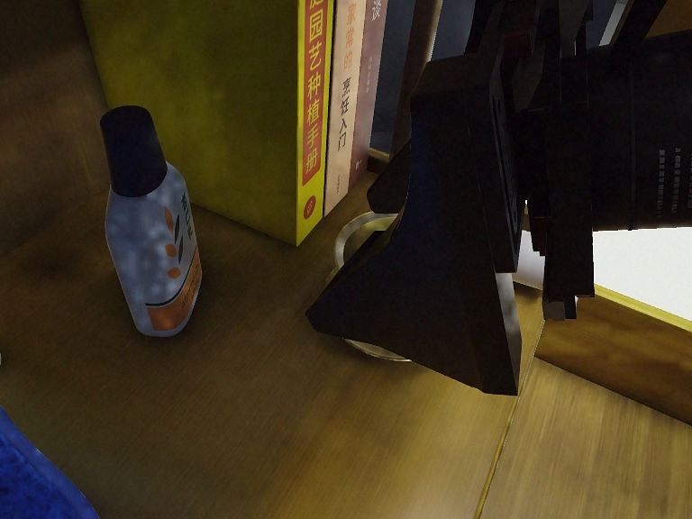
**More than 61 cm between the camera and the spot at pixel (x=163, y=204)?
[A] Yes [B] No**
[B] No

**More than 20 cm between the camera and the brown book at (x=372, y=59)?
[A] No [B] Yes**
[B] Yes

**More than 30 cm between the camera and the beige book at (x=341, y=96)?
[A] No [B] Yes**
[B] Yes

**More than 10 cm between the camera and the spot at pixel (x=447, y=463)?
[A] Yes [B] No**
[A] Yes

**More than 50 cm between the camera and the spot at pixel (x=288, y=113)?
[A] No [B] Yes**
[A] No

**More than 29 cm between the camera and the spot at pixel (x=77, y=110)?
[A] Yes [B] No**
[A] Yes

**the depth at the spot at pixel (x=184, y=274)?
[A] 32.2 cm [B] 69.4 cm [C] 14.9 cm [D] 149.5 cm**
[A] 32.2 cm

